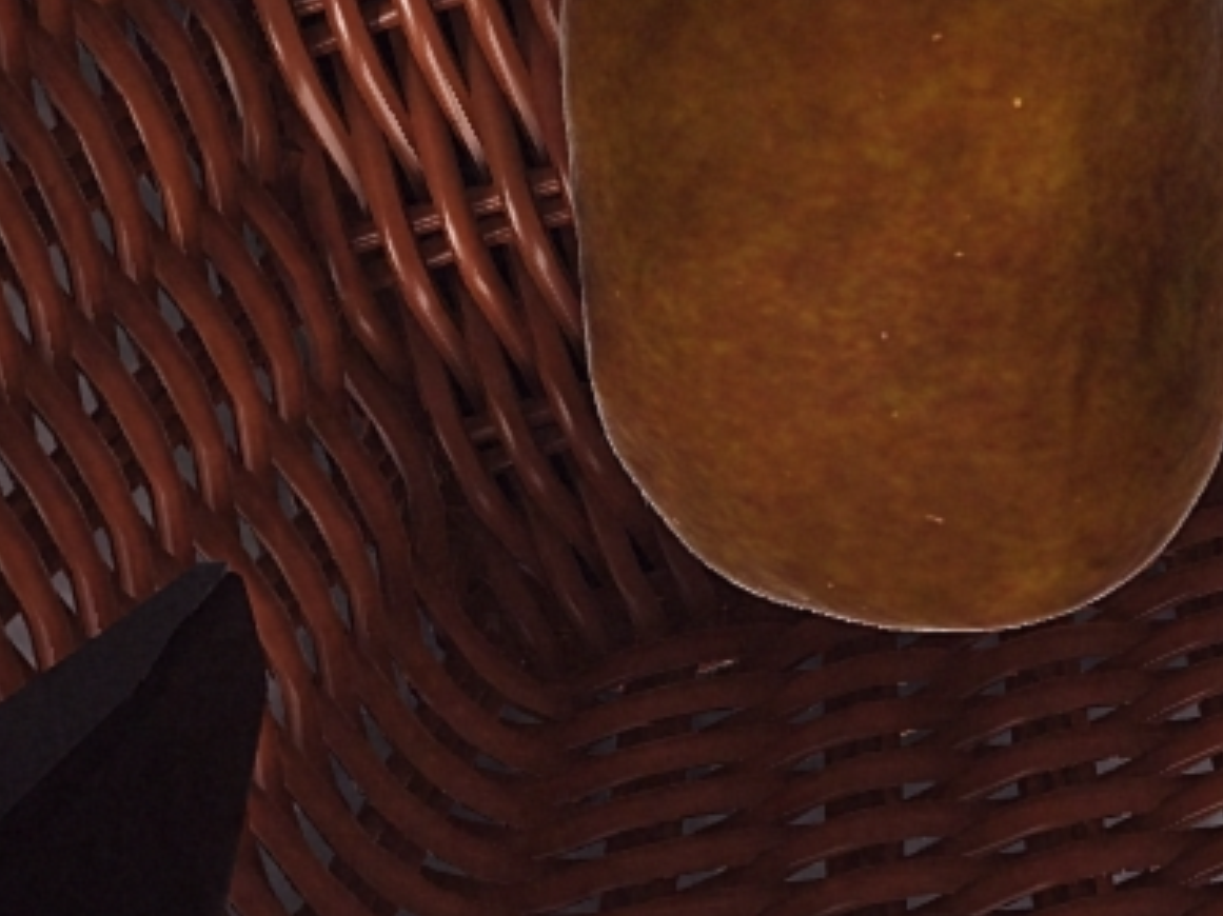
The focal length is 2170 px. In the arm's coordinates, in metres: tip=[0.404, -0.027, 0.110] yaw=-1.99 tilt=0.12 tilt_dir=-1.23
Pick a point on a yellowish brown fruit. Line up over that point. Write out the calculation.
Yellowish brown fruit: at (763, 33)
Going straight down, the gripper lands at: (847, 395)
Error right in the image ~ -0.005 m
Error up in the image ~ 0.028 m
Image right, in the arm's axes = (cos(yaw), sin(yaw)) = (cos(-1.99), sin(-1.99)) = (-0.407, -0.913)
Image up, in the arm's axes = (-sin(yaw), cos(yaw)) = (0.913, -0.407)
Move = error right * image right + error up * image up = -0.005 * (-0.407, -0.913) + 0.028 * (0.913, -0.407) = (0.028, -0.007) m
Goal = tip + move = (0.404, -0.027) + (0.028, -0.007) = (0.432, -0.034) m
Length of the move = sqrt(0.028**2 + (-0.007)**2) = 0.029 m
Already lined up (within 0.02 m)? 0.029 >= 0.02, so no
